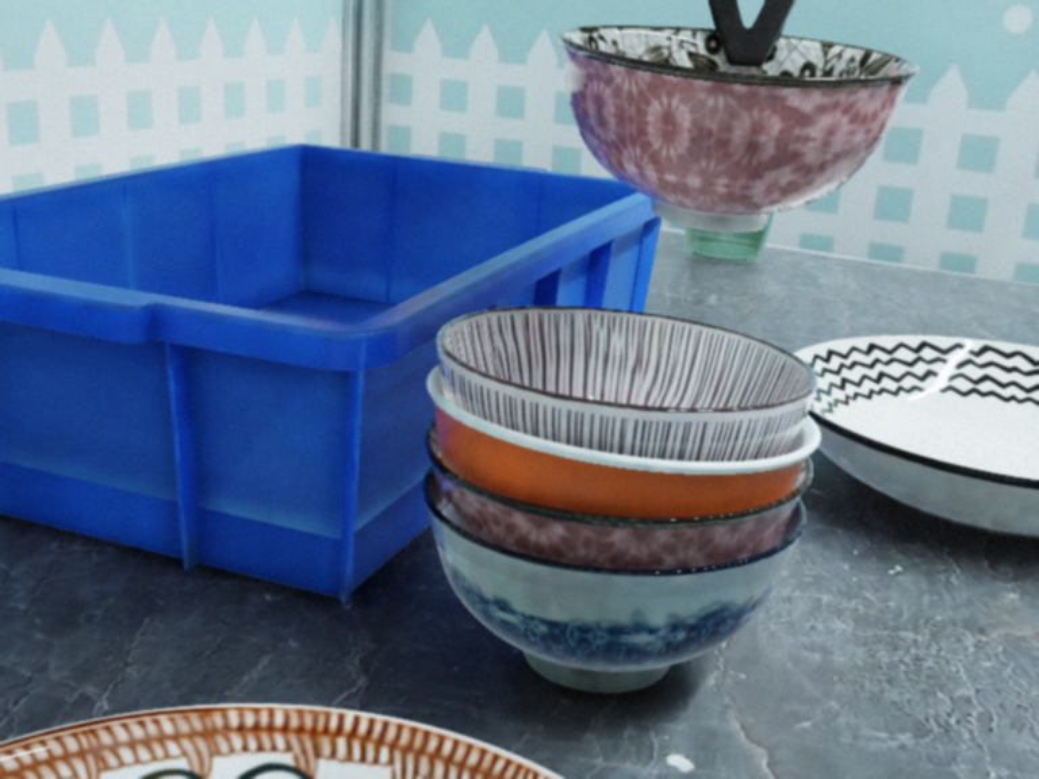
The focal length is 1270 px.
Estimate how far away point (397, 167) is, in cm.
75.3
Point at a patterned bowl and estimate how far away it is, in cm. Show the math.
Location: (821, 103)
Opposite edges: (573, 117), (879, 145)
Span in pixels = sqrt((879 - 573)**2 + (145 - 117)**2) = 307 px
True span ~ 9.7 cm
Depth = focal length * true span / span in pixels = 1270 * 9.7 / 307 = 40.1 cm
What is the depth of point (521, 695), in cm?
38.7
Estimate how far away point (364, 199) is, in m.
0.765
